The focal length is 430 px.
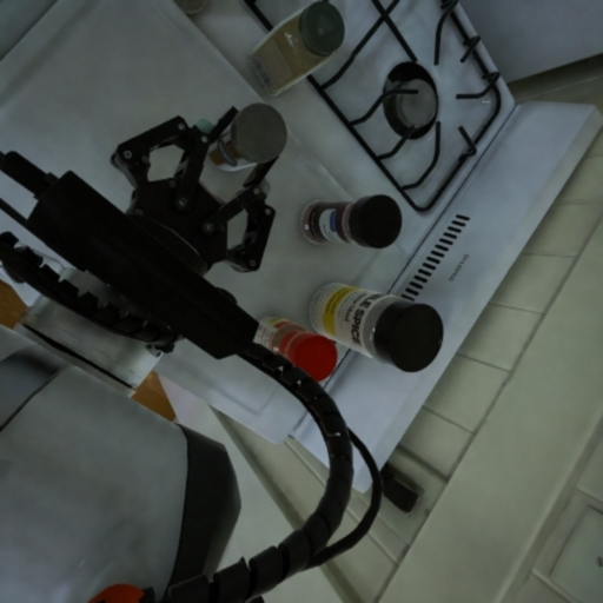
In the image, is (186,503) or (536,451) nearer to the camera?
(186,503)

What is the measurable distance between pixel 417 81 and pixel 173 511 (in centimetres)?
59.8

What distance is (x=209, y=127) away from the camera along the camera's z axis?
343mm

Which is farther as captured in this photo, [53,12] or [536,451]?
[536,451]

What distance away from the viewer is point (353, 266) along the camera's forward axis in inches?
20.79

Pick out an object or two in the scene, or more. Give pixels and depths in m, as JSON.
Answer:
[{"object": "dark spice bottle", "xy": [320, 214], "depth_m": 0.448}, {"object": "large seasoning bottle", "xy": [343, 323], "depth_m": 0.441}, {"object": "burner grate", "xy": [451, 2], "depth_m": 0.559}, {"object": "yellowish spice jar", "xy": [285, 55], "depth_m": 0.413}]

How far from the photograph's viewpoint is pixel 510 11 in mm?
607

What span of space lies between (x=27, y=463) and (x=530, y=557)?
406 millimetres

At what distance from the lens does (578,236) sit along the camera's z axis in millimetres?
537

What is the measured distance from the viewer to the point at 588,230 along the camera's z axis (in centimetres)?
53.2

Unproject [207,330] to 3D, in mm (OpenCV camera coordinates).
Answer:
(-55, 17, 252)

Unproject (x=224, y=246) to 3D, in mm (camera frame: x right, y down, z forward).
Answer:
(-62, -44, 348)

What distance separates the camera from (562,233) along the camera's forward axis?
21.95 inches

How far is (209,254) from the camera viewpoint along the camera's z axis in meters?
0.339

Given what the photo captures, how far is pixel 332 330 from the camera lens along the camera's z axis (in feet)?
1.522

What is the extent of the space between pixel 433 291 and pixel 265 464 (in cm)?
41.8

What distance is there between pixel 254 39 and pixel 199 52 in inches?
3.60
